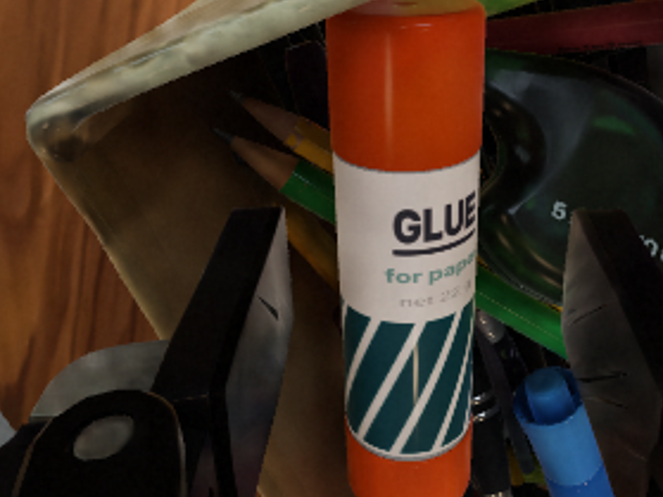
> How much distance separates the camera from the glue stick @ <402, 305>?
12.8 cm.
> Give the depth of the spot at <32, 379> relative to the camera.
29.6 cm.
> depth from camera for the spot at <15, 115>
23.2 cm.
